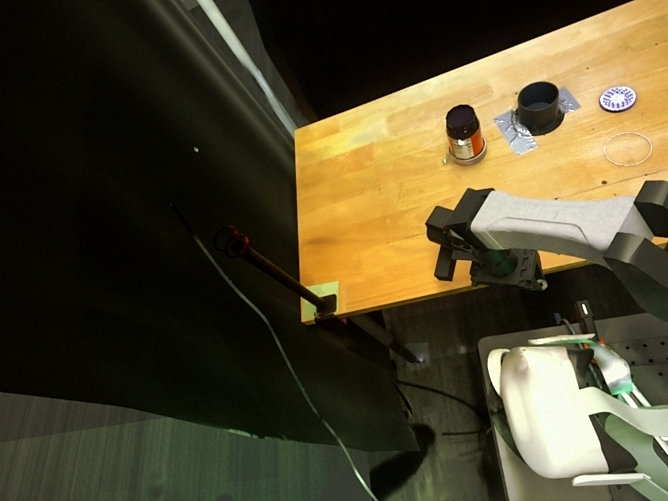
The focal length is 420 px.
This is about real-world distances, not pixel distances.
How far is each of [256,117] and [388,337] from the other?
794 mm

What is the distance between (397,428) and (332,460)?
0.408 meters

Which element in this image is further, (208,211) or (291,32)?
(291,32)

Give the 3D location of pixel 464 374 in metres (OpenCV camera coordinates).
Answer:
(0.496, 0.471, 1.598)

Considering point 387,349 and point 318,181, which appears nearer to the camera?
point 318,181

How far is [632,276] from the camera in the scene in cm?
38.8

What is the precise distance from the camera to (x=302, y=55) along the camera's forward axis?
1350mm

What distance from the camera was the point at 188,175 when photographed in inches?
29.93

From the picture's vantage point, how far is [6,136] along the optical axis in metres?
0.454

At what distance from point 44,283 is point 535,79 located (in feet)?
3.454

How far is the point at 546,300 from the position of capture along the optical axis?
1.589 m

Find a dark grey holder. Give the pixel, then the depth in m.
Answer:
(541, 117), 0.897 m

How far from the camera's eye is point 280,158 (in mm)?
1227

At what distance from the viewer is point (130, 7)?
2.450 feet

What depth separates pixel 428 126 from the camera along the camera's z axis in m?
1.061

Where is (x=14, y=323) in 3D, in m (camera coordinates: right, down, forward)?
(-0.291, 0.066, 0.382)

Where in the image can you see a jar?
(460, 128)

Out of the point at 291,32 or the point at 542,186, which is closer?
the point at 542,186

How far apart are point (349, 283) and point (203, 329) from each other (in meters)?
0.395

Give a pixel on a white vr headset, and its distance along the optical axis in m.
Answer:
(554, 398), 0.544 m
